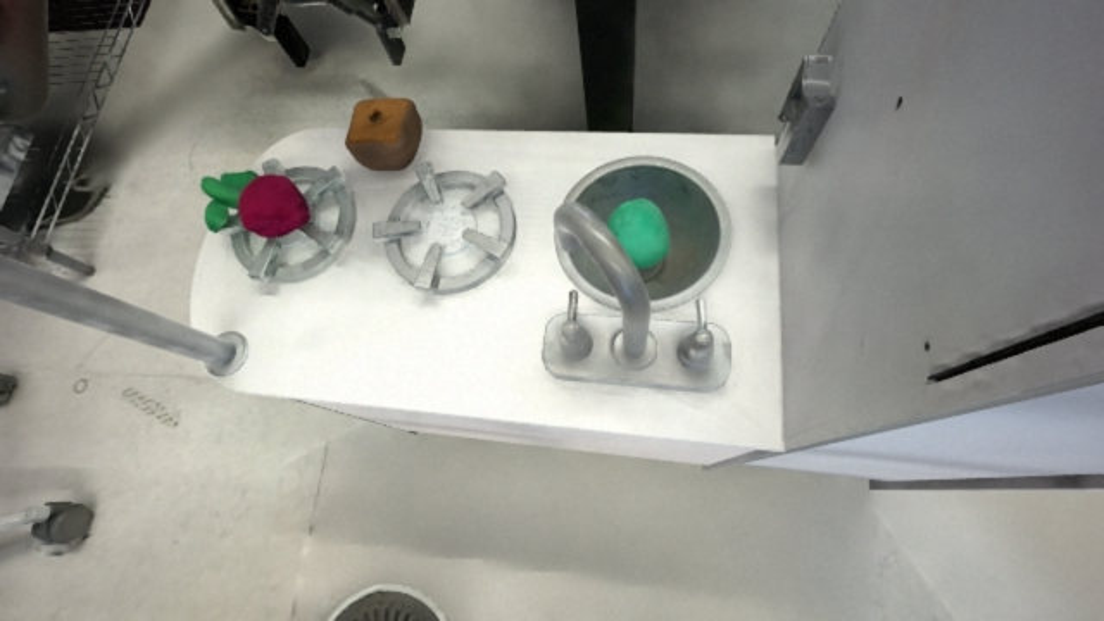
Question: Edge to edge, how wide is the orange brown block at <376, 128>?
Answer: about 7.3cm

Question: Which is closest to the camera between the tap knob at <699, 351> and the toy at <271, 204>?
Answer: the tap knob

Question: ok so the tap spout at <633, 294> and the orange brown block at <376, 128>, which one is further away from the camera in this shot
Answer: the orange brown block

